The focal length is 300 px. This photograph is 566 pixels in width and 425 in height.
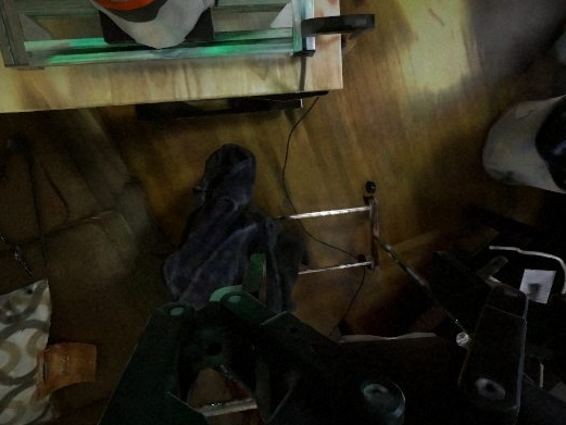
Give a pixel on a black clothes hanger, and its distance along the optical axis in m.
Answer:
(20,145), 0.803 m

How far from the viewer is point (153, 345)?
89 mm

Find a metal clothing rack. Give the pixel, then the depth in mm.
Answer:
(373, 225), 1299 mm

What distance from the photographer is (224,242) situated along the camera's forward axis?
0.865m

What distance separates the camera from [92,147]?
104.4 centimetres

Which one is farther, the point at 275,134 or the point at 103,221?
the point at 275,134

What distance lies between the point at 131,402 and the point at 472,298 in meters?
0.120

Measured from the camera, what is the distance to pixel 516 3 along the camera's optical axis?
47.48 inches

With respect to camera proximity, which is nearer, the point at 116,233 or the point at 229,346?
the point at 229,346

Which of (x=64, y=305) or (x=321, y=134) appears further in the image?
(x=321, y=134)

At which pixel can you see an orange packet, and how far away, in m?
(61, 370), 0.940 m

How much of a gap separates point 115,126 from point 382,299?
57.30 inches

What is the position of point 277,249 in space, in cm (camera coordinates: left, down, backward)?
(1.6, 13.5, -113.7)

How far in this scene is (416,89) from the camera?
1.275 m

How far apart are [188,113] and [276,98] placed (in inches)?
26.06

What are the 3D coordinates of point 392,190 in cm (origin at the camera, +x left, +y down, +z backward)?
(-51.9, -10.3, -139.3)

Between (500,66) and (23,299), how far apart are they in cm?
192.3

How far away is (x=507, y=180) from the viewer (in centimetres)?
136.0

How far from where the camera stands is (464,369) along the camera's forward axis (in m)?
0.072

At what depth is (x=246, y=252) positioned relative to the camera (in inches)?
41.52
